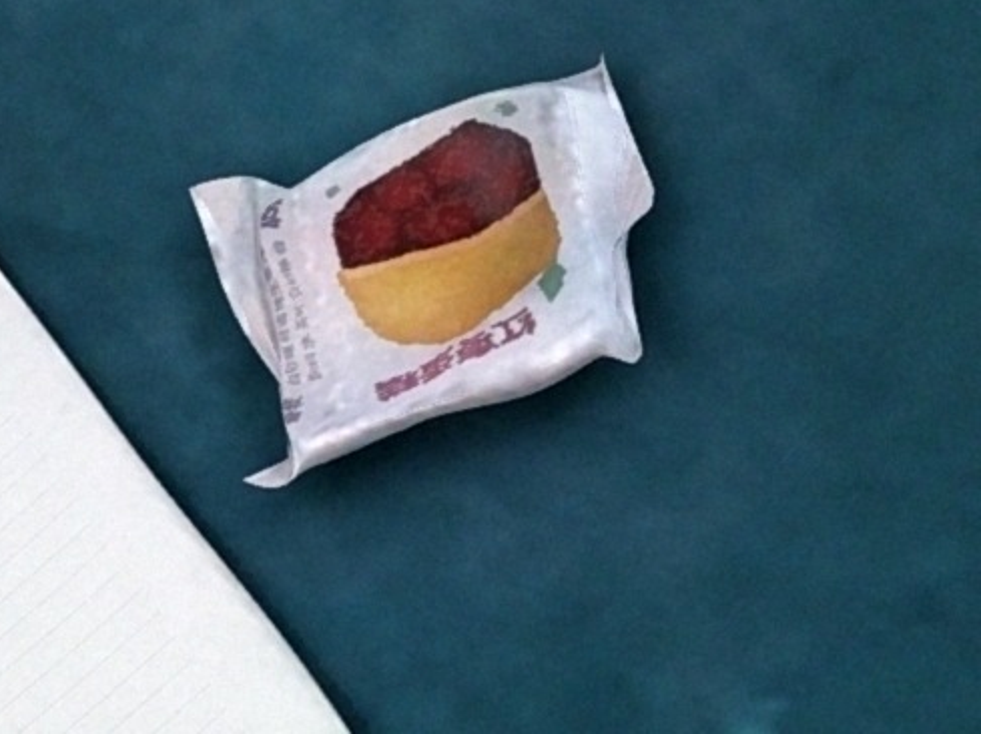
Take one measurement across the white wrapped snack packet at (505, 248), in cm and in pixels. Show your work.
Physical span ≈ 10.3 cm
Edge pixels: (246, 332), (651, 202)
Span in pixels = sqrt((651 - 246)^2 + (332 - 202)^2) = 425 px
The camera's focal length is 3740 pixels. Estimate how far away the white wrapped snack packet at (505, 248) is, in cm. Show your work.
Distance from the camera = focal length * physical span / span in pixels = 3740 * 10.3 / 425 = 90.6 cm
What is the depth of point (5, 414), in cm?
92.2
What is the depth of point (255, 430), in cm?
90.0
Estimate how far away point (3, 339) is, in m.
0.93
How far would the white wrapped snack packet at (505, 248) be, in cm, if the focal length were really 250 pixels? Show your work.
Distance from the camera = focal length * physical span / span in pixels = 250 * 10.3 / 425 = 6.1 cm
